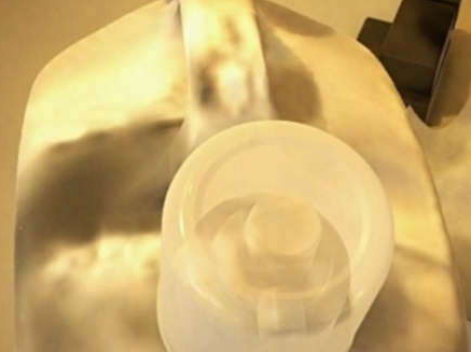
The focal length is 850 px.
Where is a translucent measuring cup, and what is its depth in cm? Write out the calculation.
Pixel: (285, 237)
Edges: (160, 249), (394, 249)
Size in the image = 394 - 160 = 234 px
Actual size ≈ 6.0 cm
Distance = focal length × actual size / size in the image = 850 × 6.0 / 234 = 21.8 cm
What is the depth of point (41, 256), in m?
0.29
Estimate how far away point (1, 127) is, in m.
0.60
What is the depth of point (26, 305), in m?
0.29
